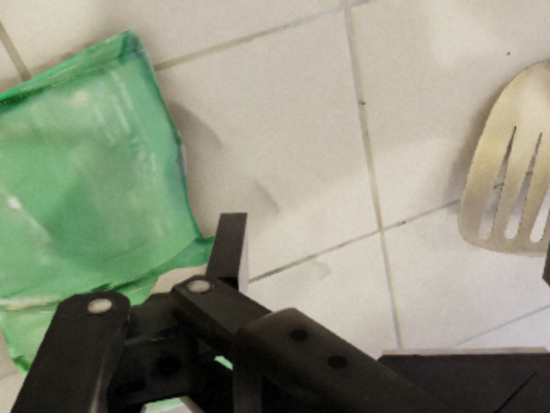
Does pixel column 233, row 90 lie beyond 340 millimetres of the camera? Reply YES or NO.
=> NO
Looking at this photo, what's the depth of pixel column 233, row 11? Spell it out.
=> one hundred ninety-eight millimetres
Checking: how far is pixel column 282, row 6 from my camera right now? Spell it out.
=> two hundred two millimetres
